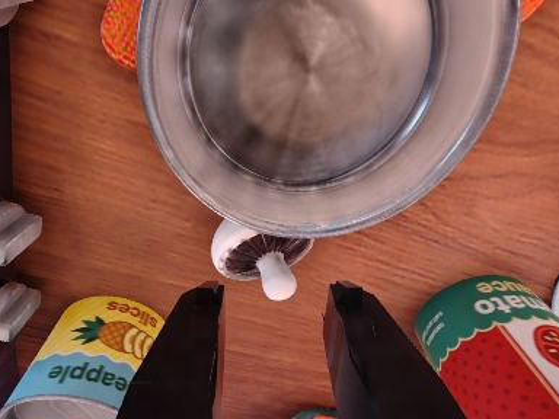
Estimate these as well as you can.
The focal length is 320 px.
[request] depth of the spot at pixel 5,66
Report lengths in centimeters. Leave out the unit.
[reply] 10.4
[request] which is nearer, the spot at pixel 205,112 or the spot at pixel 181,370
[reply] spot at pixel 181,370
[request] Find the distance between the spot at pixel 373,48 and the camera. Report lengths in centimeters. Leave out the unit.
[reply] 10.8
[request] Who's closer to the camera, the spot at pixel 211,389 or the spot at pixel 283,48?
[reply] spot at pixel 211,389
[request] Let me know the depth of the spot at pixel 457,316. Report lengths in centimeters. Leave out the unit.
[reply] 16.9
